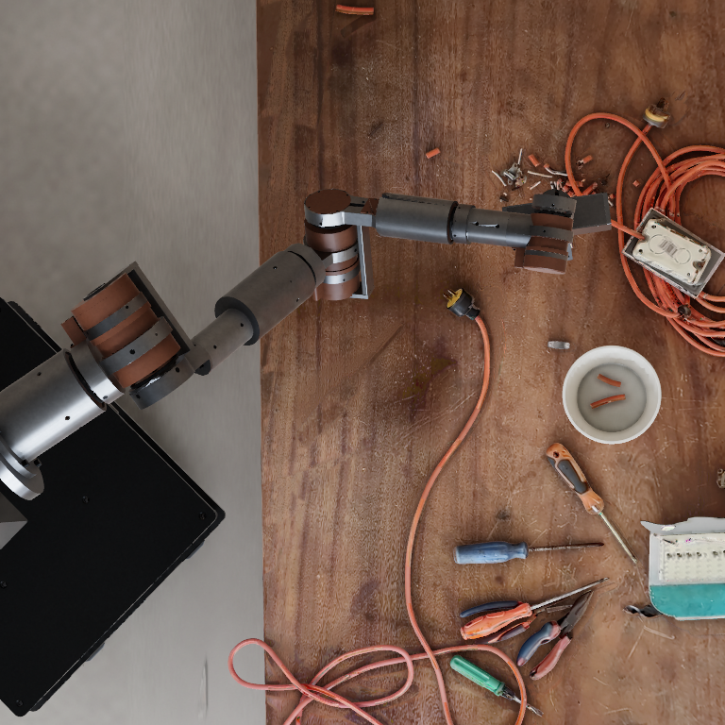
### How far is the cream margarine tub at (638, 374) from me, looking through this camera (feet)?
10.9

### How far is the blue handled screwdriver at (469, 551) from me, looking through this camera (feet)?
10.9

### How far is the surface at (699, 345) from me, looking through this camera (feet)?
10.9

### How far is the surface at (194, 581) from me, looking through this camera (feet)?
13.7

